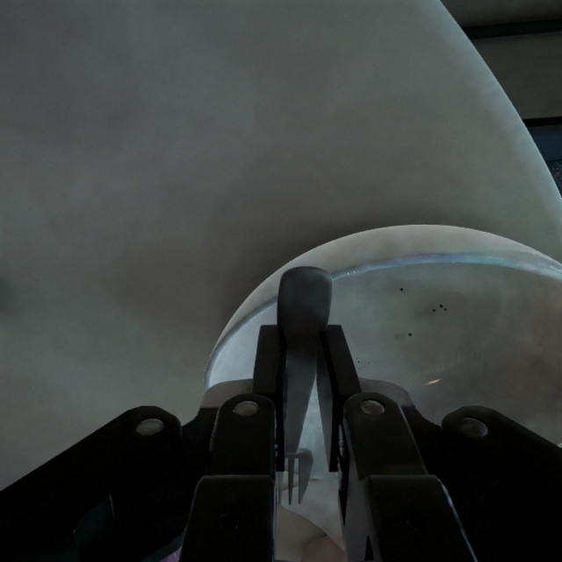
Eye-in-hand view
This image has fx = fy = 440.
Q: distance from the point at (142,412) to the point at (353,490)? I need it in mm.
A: About 43 millimeters apart.
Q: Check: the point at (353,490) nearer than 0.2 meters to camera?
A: Yes.
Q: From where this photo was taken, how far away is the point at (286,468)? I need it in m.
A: Depth: 0.246 meters.
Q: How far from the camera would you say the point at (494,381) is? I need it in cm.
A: It's roughly 24.0 centimeters from the lens.
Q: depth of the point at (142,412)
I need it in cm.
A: Estimated at 8.8 centimeters.
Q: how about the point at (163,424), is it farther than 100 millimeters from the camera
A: No.
